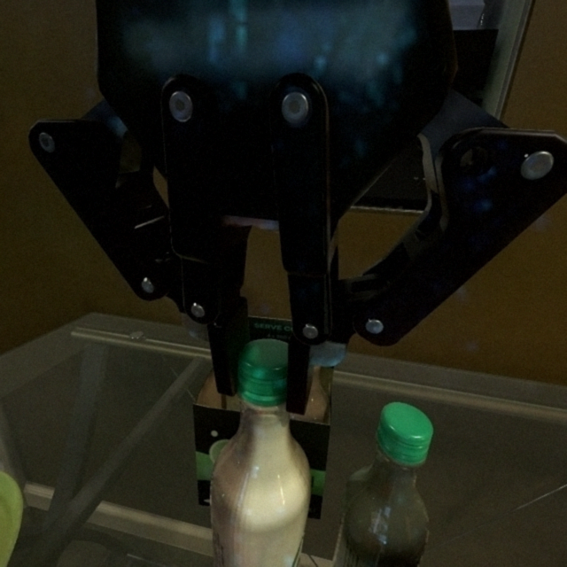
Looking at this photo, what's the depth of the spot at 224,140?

0.067m

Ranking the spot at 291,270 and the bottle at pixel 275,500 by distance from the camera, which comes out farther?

The bottle at pixel 275,500

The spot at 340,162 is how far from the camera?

0.063m

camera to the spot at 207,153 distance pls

0.064m

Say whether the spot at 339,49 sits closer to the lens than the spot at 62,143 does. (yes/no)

Yes

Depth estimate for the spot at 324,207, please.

0.062m

